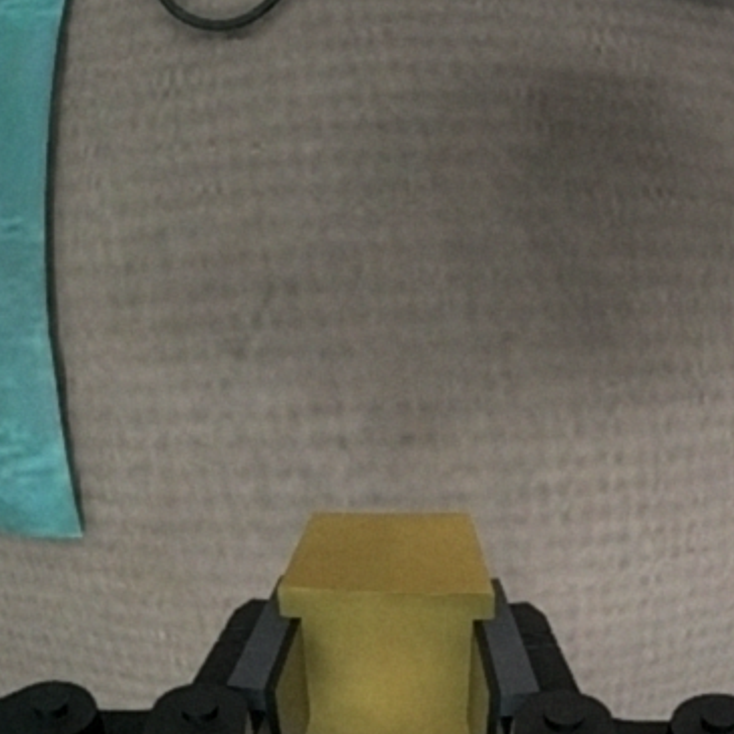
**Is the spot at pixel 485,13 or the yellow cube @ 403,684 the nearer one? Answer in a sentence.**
That would be the yellow cube @ 403,684.

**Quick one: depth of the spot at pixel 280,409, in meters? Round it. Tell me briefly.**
Roughly 0.20m.

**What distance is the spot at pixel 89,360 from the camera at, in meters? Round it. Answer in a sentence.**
The depth is 0.20m.

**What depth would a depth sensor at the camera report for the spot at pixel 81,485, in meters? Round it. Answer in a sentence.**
It's roughly 0.21m from the lens.

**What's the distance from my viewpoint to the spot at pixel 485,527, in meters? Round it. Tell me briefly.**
Estimated at 0.20m.

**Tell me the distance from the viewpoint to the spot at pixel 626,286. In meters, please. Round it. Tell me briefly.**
Somewhere near 0.19m.

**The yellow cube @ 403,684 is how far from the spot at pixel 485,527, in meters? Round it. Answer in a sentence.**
I get 0.12m.

